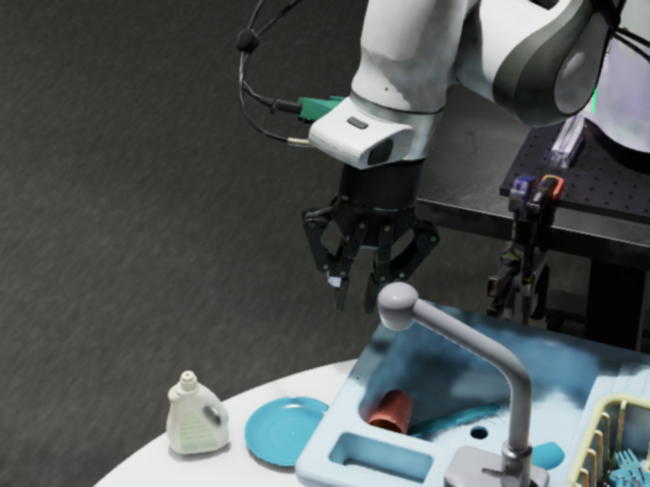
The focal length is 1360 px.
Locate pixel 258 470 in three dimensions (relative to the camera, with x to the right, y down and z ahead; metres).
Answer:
(-0.067, 0.227, 1.362)

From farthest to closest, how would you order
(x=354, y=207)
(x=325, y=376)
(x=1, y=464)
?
(x=1, y=464) > (x=325, y=376) > (x=354, y=207)

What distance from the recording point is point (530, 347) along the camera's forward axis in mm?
1359

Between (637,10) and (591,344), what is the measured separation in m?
0.521

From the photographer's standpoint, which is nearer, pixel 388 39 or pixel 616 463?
pixel 388 39

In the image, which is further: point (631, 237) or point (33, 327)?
point (33, 327)

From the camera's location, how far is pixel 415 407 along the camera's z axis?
53.81 inches

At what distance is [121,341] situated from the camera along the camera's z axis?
10.345 feet

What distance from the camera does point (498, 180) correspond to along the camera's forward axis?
1.820 m

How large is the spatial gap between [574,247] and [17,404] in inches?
64.68

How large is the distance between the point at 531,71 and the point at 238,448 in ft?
1.622

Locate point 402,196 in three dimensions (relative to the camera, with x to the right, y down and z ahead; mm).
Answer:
(72, -44, 1260)

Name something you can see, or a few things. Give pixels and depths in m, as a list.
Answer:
- yellow dish rack [582,453]: 1.217 m
- grey toy faucet [517,472]: 1.144 m
- bottle [210,431]: 1.367 m

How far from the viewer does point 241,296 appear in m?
3.267

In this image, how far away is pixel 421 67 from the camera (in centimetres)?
119.1

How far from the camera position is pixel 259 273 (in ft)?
10.950

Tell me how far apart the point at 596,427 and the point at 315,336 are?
1.913 metres

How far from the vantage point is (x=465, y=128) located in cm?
193.0
